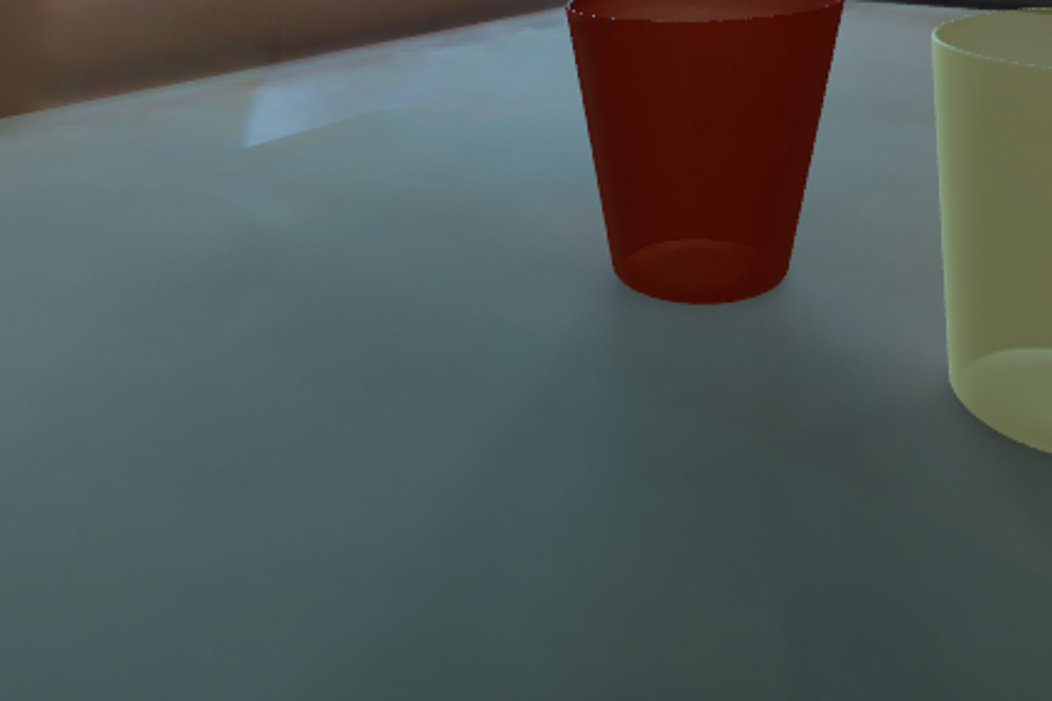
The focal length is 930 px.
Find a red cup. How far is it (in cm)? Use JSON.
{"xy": [691, 62], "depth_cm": 22.9}
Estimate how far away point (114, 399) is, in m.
0.23
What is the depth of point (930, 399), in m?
0.21
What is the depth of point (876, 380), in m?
0.22
